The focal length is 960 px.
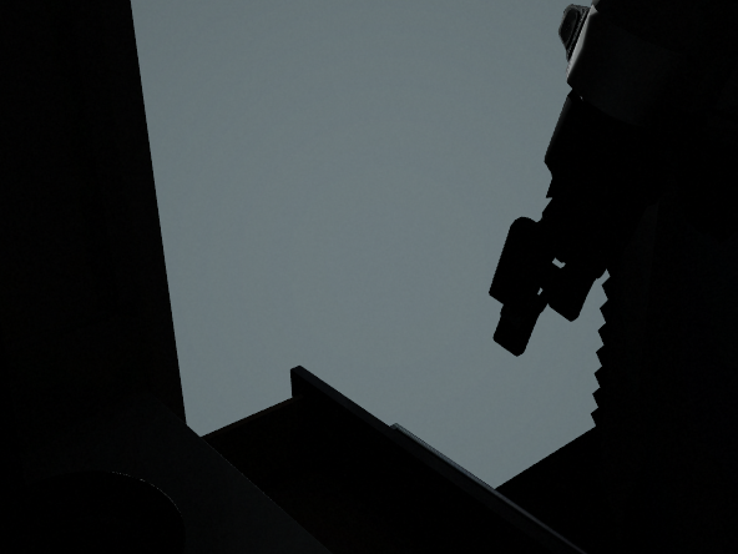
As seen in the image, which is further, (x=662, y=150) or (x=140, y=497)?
(x=662, y=150)

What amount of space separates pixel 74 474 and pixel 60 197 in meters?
0.758

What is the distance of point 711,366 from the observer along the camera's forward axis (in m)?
1.848

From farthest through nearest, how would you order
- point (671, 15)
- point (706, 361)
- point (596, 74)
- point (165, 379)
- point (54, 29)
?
point (706, 361) → point (165, 379) → point (54, 29) → point (596, 74) → point (671, 15)

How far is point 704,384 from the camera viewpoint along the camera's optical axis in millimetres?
1874

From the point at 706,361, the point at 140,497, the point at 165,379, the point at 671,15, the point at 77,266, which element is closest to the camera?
the point at 140,497

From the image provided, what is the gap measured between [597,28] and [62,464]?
77.0 cm

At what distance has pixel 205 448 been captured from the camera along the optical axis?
3.488ft

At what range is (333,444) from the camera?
1266 millimetres

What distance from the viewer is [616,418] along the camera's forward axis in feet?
6.597

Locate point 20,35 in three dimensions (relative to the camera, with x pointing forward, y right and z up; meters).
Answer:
(0.964, -0.347, 0.240)

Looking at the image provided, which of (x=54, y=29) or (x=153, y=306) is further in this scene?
(x=153, y=306)

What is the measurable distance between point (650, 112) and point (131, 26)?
0.664 metres

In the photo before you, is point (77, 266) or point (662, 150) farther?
point (77, 266)

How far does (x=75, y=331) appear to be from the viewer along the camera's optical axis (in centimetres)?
107.6

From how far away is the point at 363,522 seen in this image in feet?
3.981

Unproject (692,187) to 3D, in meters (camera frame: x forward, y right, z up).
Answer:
(0.493, 0.167, 0.046)

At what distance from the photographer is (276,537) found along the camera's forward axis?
0.931 m

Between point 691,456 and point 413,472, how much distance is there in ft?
3.386

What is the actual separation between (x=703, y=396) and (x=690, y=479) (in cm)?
20.5

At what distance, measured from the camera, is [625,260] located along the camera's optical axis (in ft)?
6.112

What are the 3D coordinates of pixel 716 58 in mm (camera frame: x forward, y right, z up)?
(503, 183, 115)

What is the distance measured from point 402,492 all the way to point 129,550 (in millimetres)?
844
